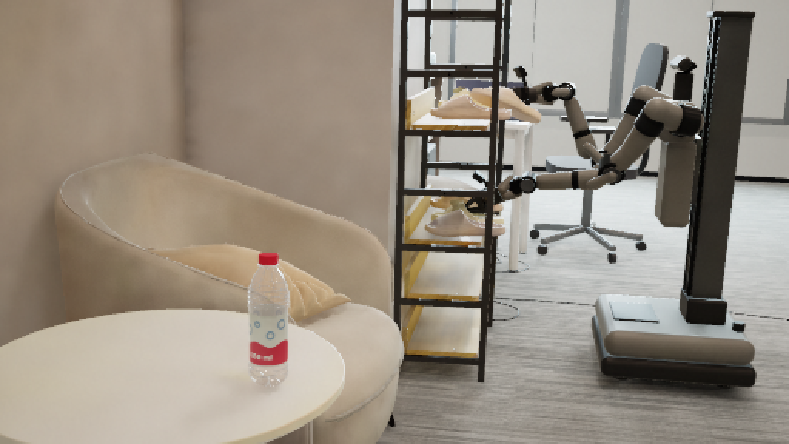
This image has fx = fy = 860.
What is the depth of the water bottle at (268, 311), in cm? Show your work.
Real size: about 20.6 cm
Opposite edges: (268, 252), (268, 383)
Size in pixels = 383 - 252 = 131 px
Distance from the camera = focal length * real size / size in pixels = 860 * 20.6 / 131 = 135.2 cm
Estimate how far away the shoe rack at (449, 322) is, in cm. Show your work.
Real size: about 129.3 cm
Opposite edges: (446, 363), (456, 9)
Size in pixels = sqrt((456 - 446)^2 + (363 - 9)^2) = 354 px
Distance from the camera = focal length * real size / size in pixels = 860 * 129.3 / 354 = 314.1 cm
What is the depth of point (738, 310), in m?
3.711
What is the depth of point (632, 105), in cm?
300.5
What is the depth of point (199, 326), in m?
1.613
